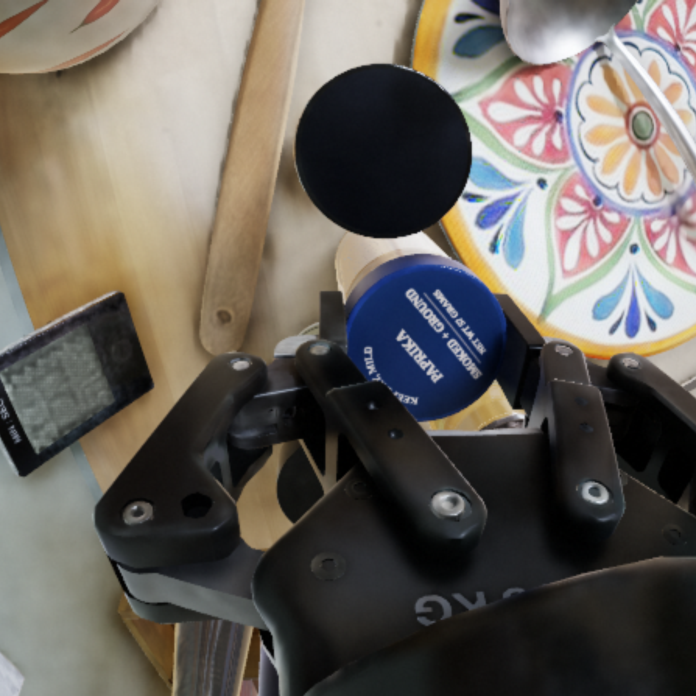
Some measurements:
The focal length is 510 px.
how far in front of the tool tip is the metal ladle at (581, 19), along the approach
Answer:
Around 97 millimetres
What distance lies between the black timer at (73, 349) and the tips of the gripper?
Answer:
Around 157 millimetres
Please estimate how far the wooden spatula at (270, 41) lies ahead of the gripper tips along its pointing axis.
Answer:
Around 89 millimetres
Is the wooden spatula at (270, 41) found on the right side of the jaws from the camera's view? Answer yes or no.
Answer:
No
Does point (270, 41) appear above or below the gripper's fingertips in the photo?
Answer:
Above
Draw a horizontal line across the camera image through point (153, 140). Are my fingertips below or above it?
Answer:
Below
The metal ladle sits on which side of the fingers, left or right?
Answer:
Right
